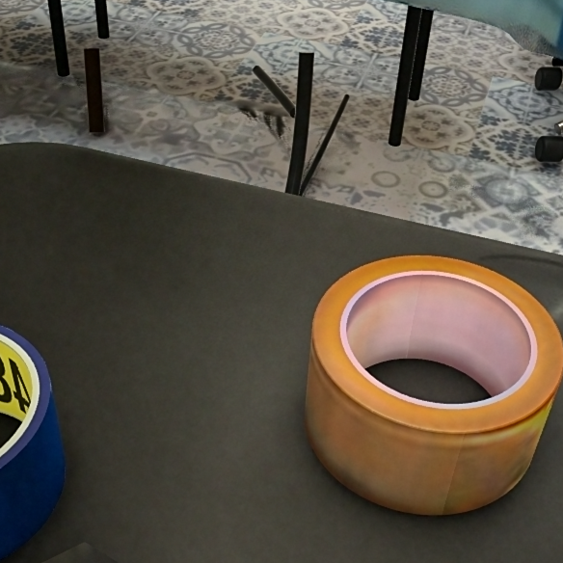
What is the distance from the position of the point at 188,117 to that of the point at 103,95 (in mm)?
209

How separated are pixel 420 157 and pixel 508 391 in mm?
1580

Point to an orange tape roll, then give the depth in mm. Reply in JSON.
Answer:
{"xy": [396, 442], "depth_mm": 329}

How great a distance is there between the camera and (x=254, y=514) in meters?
0.35

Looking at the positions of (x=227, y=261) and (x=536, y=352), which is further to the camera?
(x=227, y=261)

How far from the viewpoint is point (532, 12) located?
0.95 m

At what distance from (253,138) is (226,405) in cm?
154.6

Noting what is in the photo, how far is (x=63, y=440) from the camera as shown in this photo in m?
0.38

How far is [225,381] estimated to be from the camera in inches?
15.98

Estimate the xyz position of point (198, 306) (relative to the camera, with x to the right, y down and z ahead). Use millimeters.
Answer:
(-41, 12, 443)

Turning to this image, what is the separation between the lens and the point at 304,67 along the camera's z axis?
1.42m

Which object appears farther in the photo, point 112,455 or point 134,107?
point 134,107

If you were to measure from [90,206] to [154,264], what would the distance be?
63 mm

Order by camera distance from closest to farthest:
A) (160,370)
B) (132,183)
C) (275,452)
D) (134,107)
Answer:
(275,452) → (160,370) → (132,183) → (134,107)

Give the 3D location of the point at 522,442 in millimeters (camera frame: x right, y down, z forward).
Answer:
(93, 62, 340)

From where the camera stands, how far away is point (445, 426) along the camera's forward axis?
0.32 meters

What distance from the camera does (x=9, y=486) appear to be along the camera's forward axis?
1.032 feet

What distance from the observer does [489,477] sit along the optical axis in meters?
0.34
